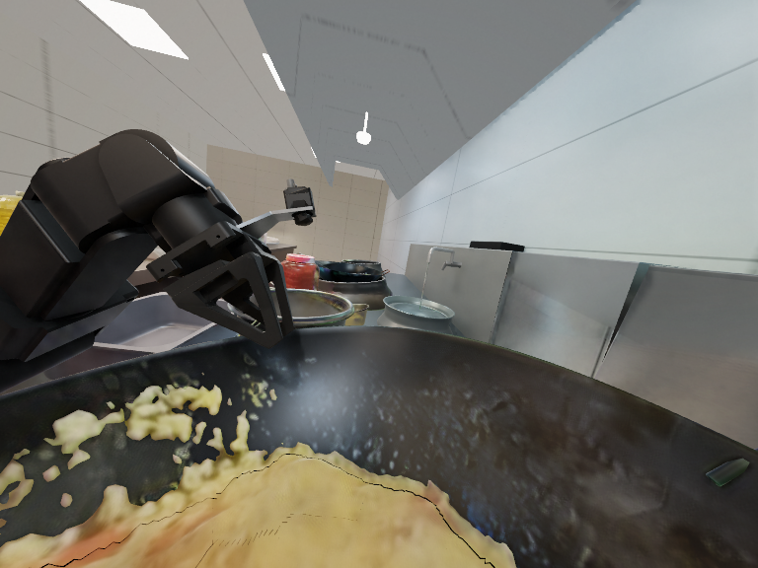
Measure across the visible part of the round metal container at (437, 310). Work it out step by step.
True size ≈ 34.6 cm
Edges: (384, 298), (453, 316)
Size in the image = √((453 − 384)² + (316 − 298)²) = 71 px
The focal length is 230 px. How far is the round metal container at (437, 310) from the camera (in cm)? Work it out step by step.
Depth = focal length × true size / size in the image = 230 × 34.6 / 71 = 112.1 cm
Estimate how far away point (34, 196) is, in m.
0.191
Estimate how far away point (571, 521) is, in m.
0.193
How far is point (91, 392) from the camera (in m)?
0.217
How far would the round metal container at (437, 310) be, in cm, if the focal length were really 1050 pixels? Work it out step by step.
Depth = focal length × true size / size in the image = 1050 × 34.6 / 71 = 511.7 cm
